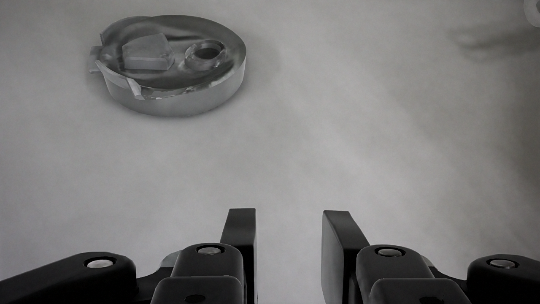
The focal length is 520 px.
Q1. Which one is closer up, pixel 69,164 or pixel 147,258?
a: pixel 69,164
b: pixel 147,258
A1. b

Q2. In the actual world, the grey flask lid at pixel 168,79 is how far from pixel 498,51?
a: 8 inches
b: 5 inches
A2. a

Q3. Now determine: pixel 371,195 or pixel 485,87, which is farther from the camera?
a: pixel 371,195
b: pixel 485,87
A3. b

Q4. Range to the grey flask lid at pixel 168,79?
a: 11 inches
b: 37 inches
c: 65 inches
d: 20 inches
A4. a

Q5. Out of pixel 498,51 and pixel 249,145, which is closer in?
a: pixel 249,145
b: pixel 498,51
A5. a

